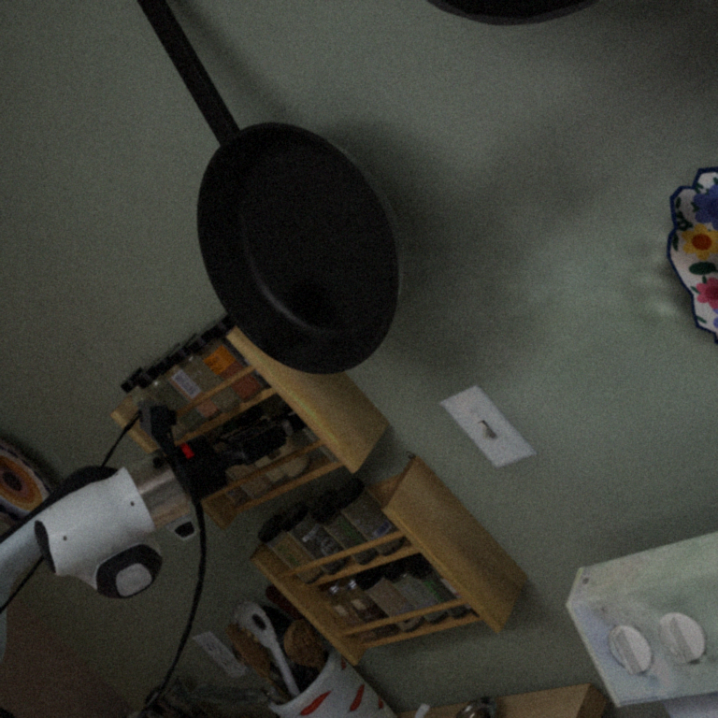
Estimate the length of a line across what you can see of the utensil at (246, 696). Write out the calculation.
True size ≈ 15.7 cm
Endpoints: (190, 693), (287, 699)
Size in pixels = √((287 − 190)² + (699 − 693)²) = 97 px
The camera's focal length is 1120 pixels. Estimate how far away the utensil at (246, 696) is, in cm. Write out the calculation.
Depth = focal length × true size ÷ size in pixels = 1120 × 15.7 ÷ 97 = 181.3 cm
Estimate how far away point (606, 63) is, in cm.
101.0
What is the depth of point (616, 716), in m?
1.61
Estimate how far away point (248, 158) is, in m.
1.19
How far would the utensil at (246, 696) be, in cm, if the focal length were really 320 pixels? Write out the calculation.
Depth = focal length × true size ÷ size in pixels = 320 × 15.7 ÷ 97 = 51.8 cm
